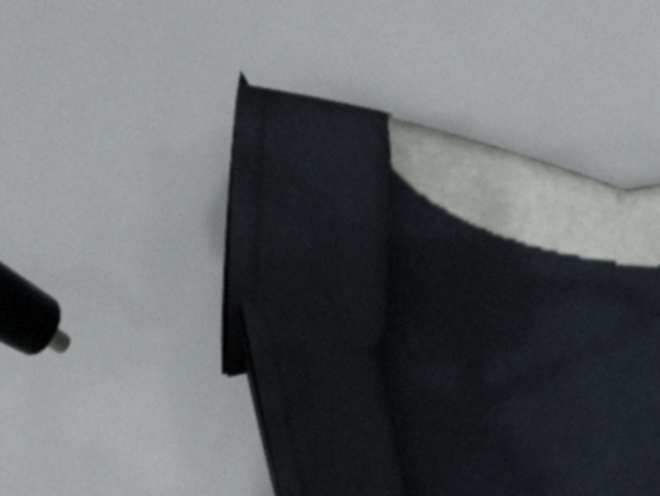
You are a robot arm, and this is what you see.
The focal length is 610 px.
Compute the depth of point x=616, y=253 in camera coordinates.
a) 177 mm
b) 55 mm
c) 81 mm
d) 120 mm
a
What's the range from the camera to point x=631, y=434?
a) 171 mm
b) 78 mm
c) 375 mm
a
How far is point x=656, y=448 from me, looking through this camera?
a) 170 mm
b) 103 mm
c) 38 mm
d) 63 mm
a
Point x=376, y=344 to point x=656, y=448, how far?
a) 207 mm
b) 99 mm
b
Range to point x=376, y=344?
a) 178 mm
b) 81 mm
a
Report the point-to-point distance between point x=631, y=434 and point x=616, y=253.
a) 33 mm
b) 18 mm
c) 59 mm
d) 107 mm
c
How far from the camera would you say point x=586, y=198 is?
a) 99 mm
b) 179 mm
b
